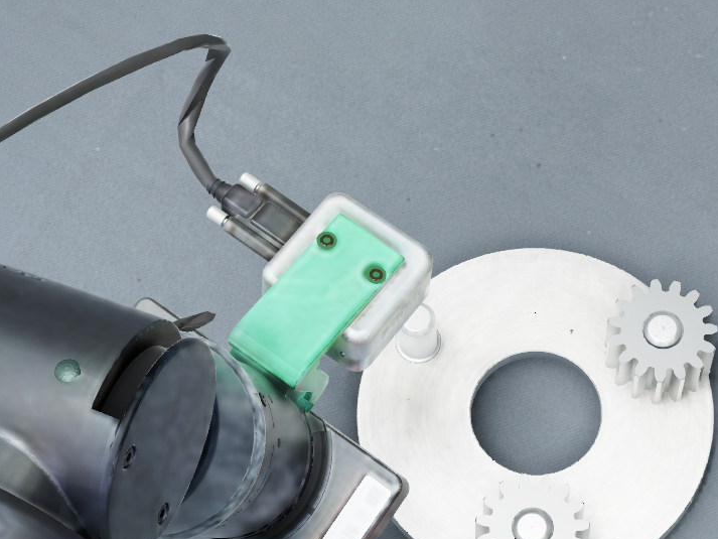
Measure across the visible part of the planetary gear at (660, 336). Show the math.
Physical size: about 4.4 cm
Endpoints: (650, 397), (670, 286)
Size in pixels = sqrt((670 - 650)^2 + (397 - 286)^2) = 113 px
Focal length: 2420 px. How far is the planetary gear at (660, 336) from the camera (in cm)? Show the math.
Depth = focal length * physical size / size in pixels = 2420 * 4.4 / 113 = 94.2 cm
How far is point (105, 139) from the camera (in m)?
0.970
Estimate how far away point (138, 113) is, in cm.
97.4
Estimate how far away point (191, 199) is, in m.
0.963
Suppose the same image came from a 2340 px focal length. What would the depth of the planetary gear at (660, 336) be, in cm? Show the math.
Depth = focal length * physical size / size in pixels = 2340 * 4.4 / 113 = 91.1 cm
